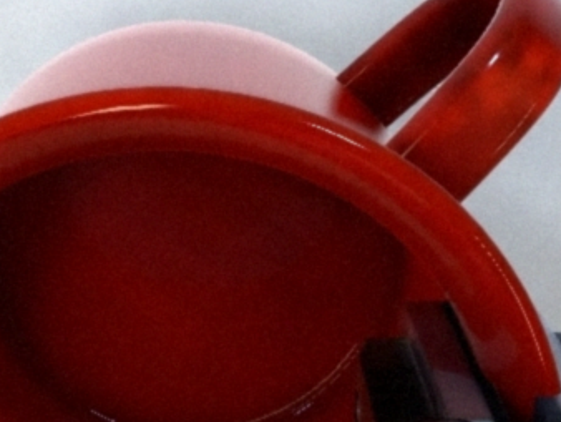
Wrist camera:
Query: Taking depth into account, what's the distance between the spot at pixel (324,52) and the spot at pixel (190,211) in centimetres? Answer in a sentence.
Result: The distance of the spot at pixel (324,52) from the spot at pixel (190,211) is about 5.1 cm.
Query: Estimate the distance between the camera and the spot at pixel (190,211). [centimetres] Answer in a sentence.
Result: The camera is separated from the spot at pixel (190,211) by 21.1 cm.
Query: What's the z-distance of the spot at pixel (268,185) from the camera in centimetres? Answer in a sentence.
Result: The camera sees the spot at pixel (268,185) at a depth of 21.1 cm.
Query: the depth at the spot at pixel (302,175) in centimetres? Answer in a sentence.
Result: The depth of the spot at pixel (302,175) is 13.1 cm.
Query: Distance between the spot at pixel (453,260) and the spot at pixel (90,185) please
[centimetres] Answer in a sentence.
Result: The distance of the spot at pixel (453,260) from the spot at pixel (90,185) is about 9.4 cm.
Query: Report the depth value at the spot at pixel (453,260). [centimetres] Answer in a sentence.
Result: From the lens, the spot at pixel (453,260) is about 13.2 cm away.
